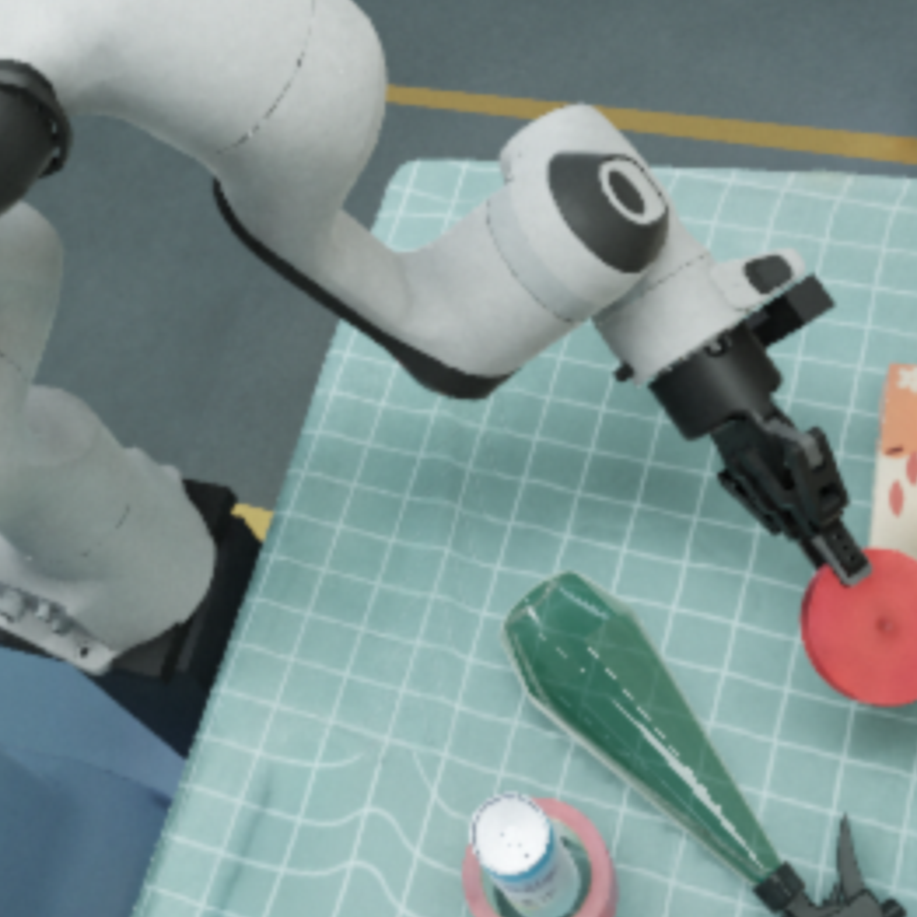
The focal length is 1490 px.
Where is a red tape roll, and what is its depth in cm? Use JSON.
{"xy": [575, 824], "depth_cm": 101.7}
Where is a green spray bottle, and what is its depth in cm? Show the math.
Position in the image: (621, 719)
Endpoints: (522, 595), (776, 850)
Span in the image = sqrt((776 - 522)^2 + (850 - 595)^2) = 360 px
Real span: about 23.7 cm
Distance = focal length * real span / span in the image = 1490 * 23.7 / 360 = 98.1 cm
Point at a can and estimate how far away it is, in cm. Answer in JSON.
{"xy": [533, 841], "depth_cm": 92.3}
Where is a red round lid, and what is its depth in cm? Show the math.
Position in the image: (911, 614)
Endpoints: (862, 581), (905, 703)
Span in the image = sqrt((905 - 862)^2 + (703 - 581)^2) = 129 px
Real span: about 7.7 cm
Distance = focal length * real span / span in the image = 1490 * 7.7 / 129 = 88.9 cm
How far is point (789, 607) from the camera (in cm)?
110.8
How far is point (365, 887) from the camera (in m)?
1.08
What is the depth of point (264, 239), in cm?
80.3
